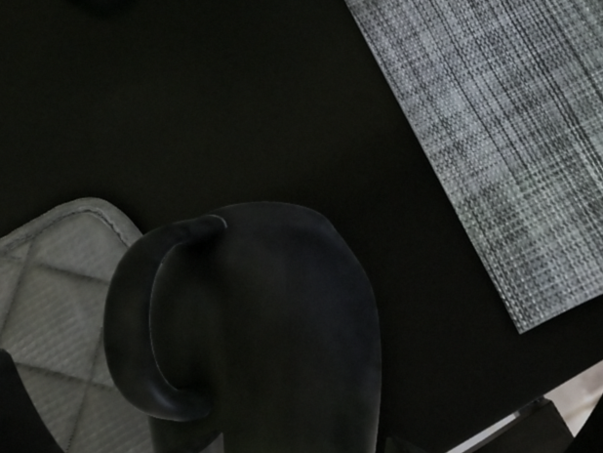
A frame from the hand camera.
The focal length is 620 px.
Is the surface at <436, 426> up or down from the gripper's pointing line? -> Down.
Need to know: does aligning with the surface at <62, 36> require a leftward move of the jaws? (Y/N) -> Y.
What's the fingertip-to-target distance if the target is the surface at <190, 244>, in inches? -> Roughly 4.8in.
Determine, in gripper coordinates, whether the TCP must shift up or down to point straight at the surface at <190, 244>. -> Down.
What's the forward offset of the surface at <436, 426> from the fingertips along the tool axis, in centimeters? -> Roughly 11.8cm.
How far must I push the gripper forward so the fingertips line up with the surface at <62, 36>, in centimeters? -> Roughly 26.3cm.
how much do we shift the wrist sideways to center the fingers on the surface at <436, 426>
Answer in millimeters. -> 64mm to the right.
